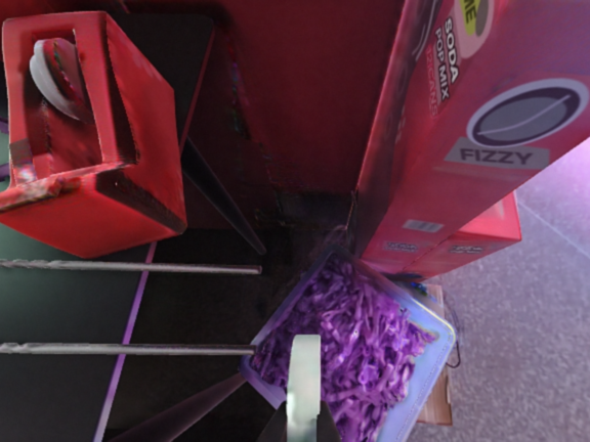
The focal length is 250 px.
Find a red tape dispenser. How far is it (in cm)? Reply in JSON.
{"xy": [132, 149], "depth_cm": 14.0}
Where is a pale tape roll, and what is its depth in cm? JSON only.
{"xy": [309, 350], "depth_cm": 9.3}
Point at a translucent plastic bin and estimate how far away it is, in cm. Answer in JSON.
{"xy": [431, 358], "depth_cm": 46.2}
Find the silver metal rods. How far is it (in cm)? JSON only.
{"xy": [196, 350], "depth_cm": 13.9}
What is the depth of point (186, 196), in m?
0.697
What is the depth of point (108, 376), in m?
0.139
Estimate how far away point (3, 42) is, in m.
0.147
